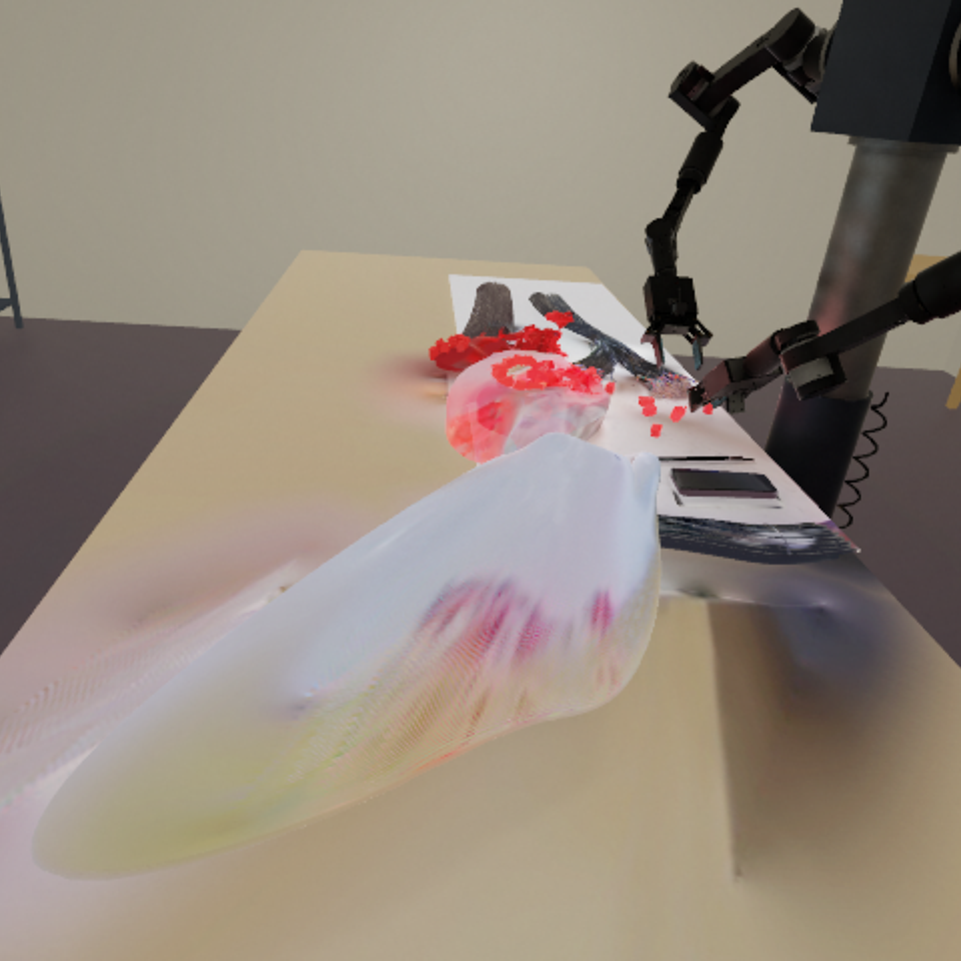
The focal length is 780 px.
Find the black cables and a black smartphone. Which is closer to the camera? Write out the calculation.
Black cables: at (797, 545), depth: about 109.3 cm
Black smartphone: at (751, 487), depth: about 128.2 cm
Depths: 109.3 < 128.2
Answer: black cables
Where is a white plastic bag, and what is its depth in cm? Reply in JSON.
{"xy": [523, 587], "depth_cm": 88.8}
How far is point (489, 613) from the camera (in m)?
0.84
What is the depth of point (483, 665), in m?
0.77
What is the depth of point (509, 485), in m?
1.09
